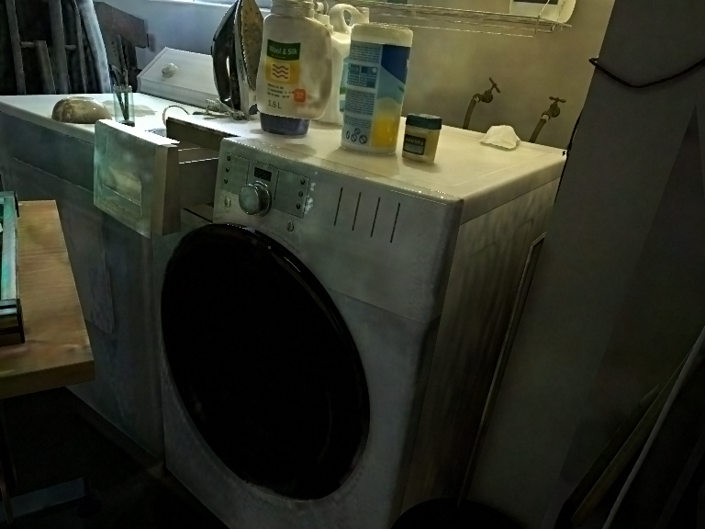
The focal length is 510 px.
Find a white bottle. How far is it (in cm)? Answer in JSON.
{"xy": [306, 57], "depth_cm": 85.4}
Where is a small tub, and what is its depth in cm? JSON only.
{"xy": [421, 150], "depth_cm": 89.4}
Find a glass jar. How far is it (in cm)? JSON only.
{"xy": [124, 99], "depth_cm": 123.8}
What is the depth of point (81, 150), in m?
1.236
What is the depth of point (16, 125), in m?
1.387
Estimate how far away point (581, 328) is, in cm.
68.7
